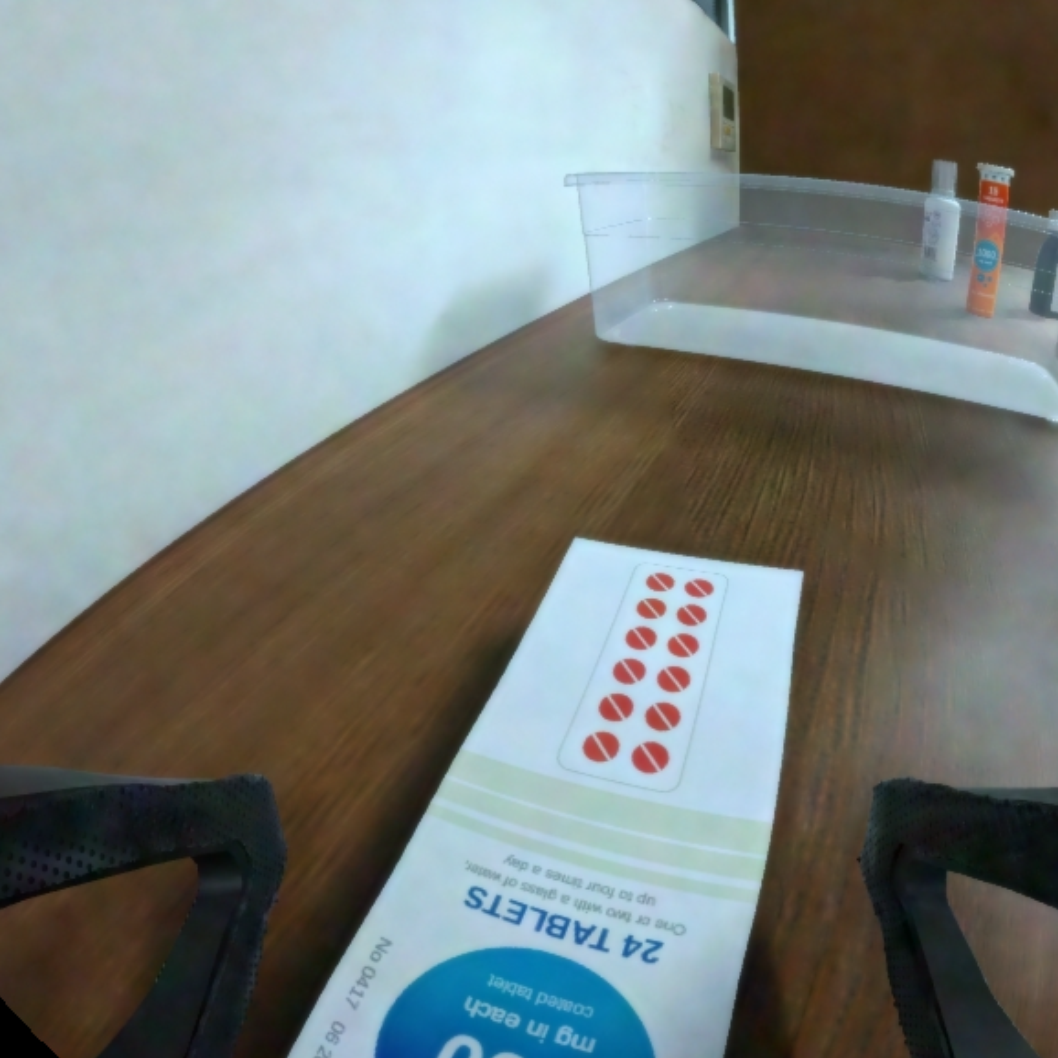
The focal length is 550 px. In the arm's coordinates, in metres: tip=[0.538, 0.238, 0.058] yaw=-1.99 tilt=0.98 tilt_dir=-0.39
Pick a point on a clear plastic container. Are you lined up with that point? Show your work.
Clear plastic container: pixel (903, 264)
Spot straight below the gripper: (576, 890)
Offset right in the picture ≈ 0.147 m
Offset up in the picture ≈ 0.209 m
Picture right, in the arm's axes = (cos(yaw), sin(yaw)) = (cos(-1.99), sin(-1.99)) = (-0.407, -0.913)
Picture up, in the arm's axes = (-sin(yaw), cos(yaw)) = (0.913, -0.407)
Move = offset right × picture right + offset up × picture up = 0.147 × (-0.407, -0.913) + 0.209 × (0.913, -0.407) = (0.131, -0.219) m
Goal = tip + move = (0.538, 0.238) + (0.131, -0.219) = (0.669, 0.019) m
Distance to move = √(0.131² + (-0.219)²) = 0.255 m
Lined up (within 0.02 m)? 0.255 ≥ 0.02, so no
